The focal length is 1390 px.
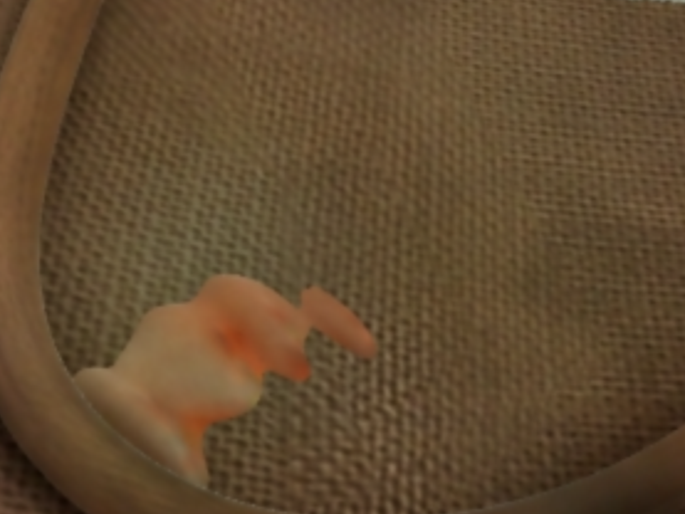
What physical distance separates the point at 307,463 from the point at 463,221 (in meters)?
0.061

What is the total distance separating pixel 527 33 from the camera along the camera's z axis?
280 mm

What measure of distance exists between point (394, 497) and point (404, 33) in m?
0.104

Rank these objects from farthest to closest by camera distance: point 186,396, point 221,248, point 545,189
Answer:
point 545,189 → point 221,248 → point 186,396

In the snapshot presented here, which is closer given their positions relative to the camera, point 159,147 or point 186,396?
point 186,396

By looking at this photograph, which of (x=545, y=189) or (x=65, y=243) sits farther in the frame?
(x=545, y=189)

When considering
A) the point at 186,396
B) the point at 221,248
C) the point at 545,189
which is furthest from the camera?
the point at 545,189

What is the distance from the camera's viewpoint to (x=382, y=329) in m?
0.230

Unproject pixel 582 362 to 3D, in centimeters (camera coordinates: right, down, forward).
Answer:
(4.0, 1.8, 23.1)

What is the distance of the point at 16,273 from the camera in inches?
7.92

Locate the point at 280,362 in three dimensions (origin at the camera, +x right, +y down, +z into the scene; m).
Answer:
(-0.010, 0.017, 0.221)

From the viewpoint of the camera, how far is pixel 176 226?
0.235m

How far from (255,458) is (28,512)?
0.034m

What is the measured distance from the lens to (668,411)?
0.741 feet

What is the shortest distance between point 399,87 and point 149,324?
0.250ft

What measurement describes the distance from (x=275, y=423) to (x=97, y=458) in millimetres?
38

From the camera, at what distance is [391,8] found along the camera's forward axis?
27.7 centimetres

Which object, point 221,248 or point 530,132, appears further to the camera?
point 530,132

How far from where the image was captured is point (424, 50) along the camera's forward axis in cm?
27.2

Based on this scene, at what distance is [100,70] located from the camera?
25.1cm

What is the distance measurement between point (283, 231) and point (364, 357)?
2.9 cm

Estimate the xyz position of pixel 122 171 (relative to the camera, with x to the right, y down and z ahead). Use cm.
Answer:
(-3.7, -1.4, 23.9)

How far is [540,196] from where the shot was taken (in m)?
0.255
